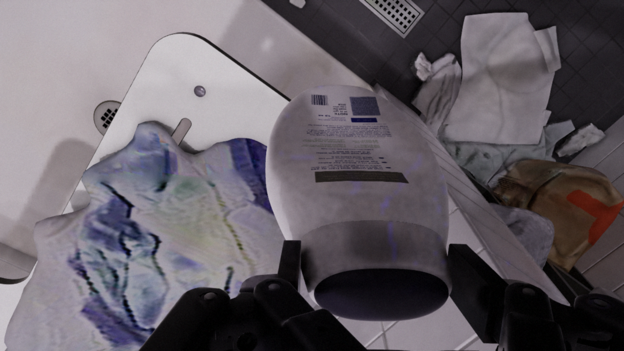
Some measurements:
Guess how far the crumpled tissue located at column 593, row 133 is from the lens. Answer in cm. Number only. 102.2
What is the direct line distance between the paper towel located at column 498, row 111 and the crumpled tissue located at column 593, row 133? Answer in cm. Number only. 30.4
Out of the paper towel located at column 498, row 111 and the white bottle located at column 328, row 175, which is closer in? white bottle
